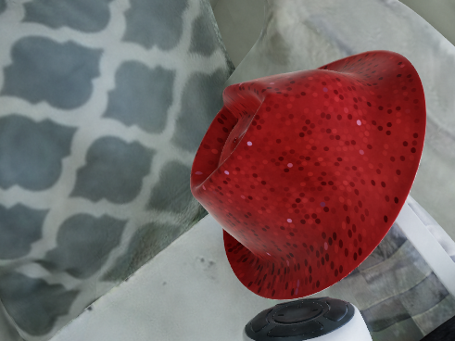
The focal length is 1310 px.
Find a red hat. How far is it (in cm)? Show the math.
Position in the image: (287, 225)
Edges: (290, 72), (341, 278)
Apparent size = sqrt((341 - 290)^2 + (278 - 72)^2) = 212 px
Actual size ≈ 15.8 cm
Depth = focal length * actual size / apparent size = 1310 * 15.8 / 212 = 97.6 cm
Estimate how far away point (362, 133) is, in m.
0.956
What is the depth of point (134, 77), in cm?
131.9
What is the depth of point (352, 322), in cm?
77.8
